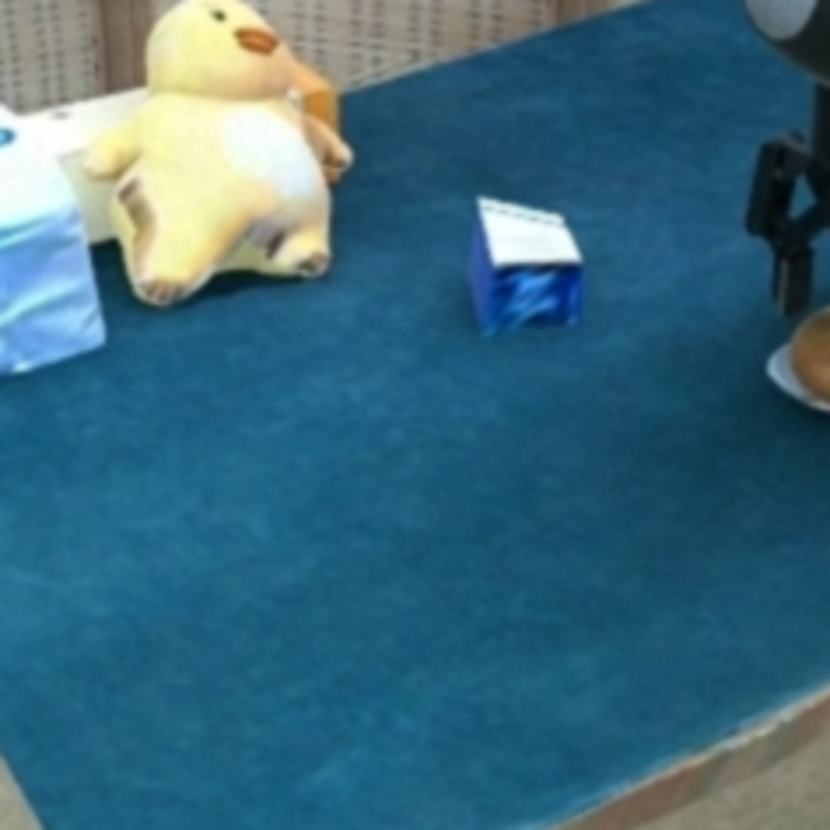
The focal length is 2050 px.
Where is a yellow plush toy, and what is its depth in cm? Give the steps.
Location: (180, 183)
Edge pixels: (156, 25), (265, 272)
Size in pixels = √((265 − 156)² + (272 − 25)²) = 270 px
Actual size ≈ 17.7 cm
Depth = focal length × actual size ÷ size in pixels = 2050 × 17.7 ÷ 270 = 134.4 cm
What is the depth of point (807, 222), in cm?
111.5
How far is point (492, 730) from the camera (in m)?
0.925
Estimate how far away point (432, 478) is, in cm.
110.2
